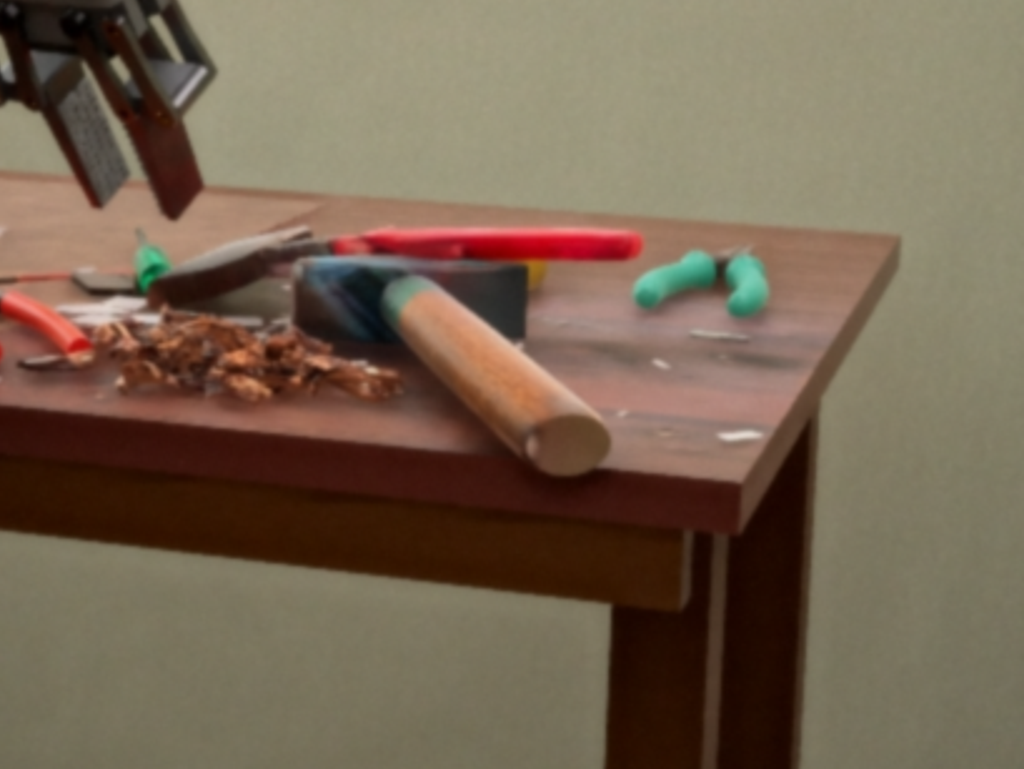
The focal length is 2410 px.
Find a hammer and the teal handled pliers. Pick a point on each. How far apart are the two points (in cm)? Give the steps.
Hammer: pixel (461, 354), depth ≈ 96.1 cm
Teal handled pliers: pixel (747, 286), depth ≈ 118.4 cm
Offset in the image plane ≈ 15.1 cm
Depth offset = 118.4 - 96.1 = 22.3 cm
Straight-line distance = √(offset in the image plane² + depth offset²) = √(15.1² + 22.3²) = 26.9 cm
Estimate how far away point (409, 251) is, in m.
1.11
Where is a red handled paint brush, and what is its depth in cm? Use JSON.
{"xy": [246, 269], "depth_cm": 114.4}
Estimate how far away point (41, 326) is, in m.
1.09
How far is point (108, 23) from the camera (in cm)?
93.2
